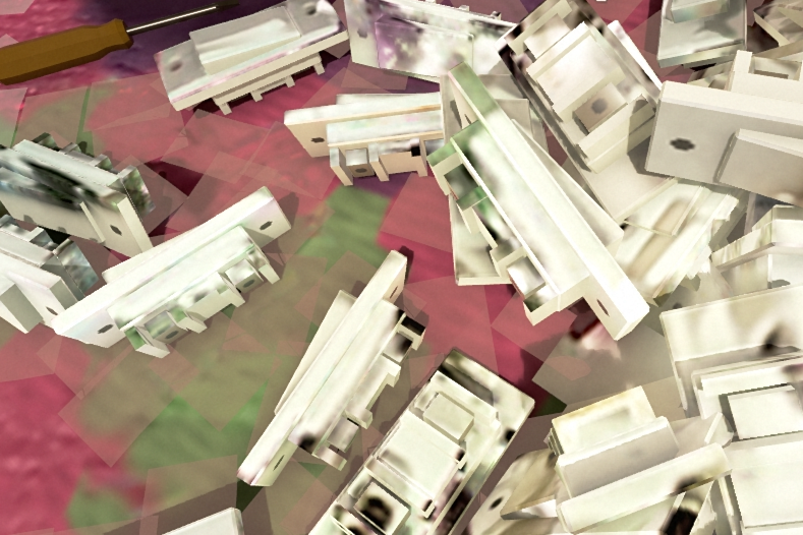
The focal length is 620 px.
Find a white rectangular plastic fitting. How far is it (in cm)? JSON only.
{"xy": [306, 30], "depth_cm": 18.9}
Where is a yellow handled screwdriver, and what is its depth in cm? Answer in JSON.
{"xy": [23, 69], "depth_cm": 20.1}
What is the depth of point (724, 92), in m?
0.098
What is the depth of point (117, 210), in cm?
15.4
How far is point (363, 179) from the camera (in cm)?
18.0
